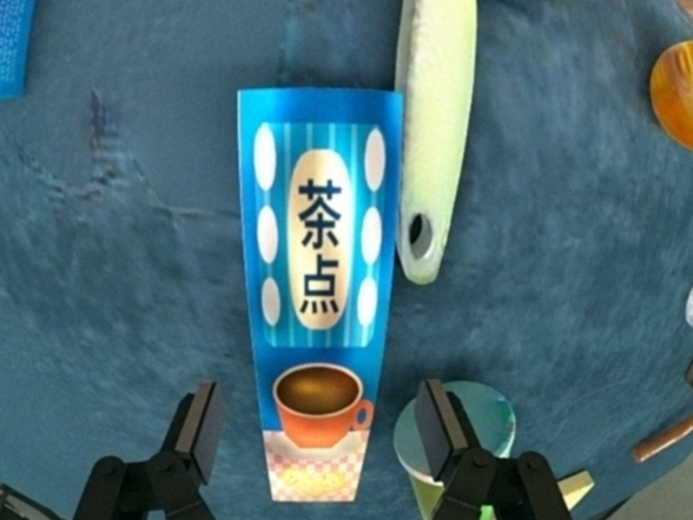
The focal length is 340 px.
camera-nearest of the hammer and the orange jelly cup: orange jelly cup
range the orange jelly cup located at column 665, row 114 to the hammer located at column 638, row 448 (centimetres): 48.2
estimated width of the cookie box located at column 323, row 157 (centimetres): 5.1
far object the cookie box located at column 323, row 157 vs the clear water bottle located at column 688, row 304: clear water bottle
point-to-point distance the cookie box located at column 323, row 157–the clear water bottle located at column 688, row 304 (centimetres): 38.3
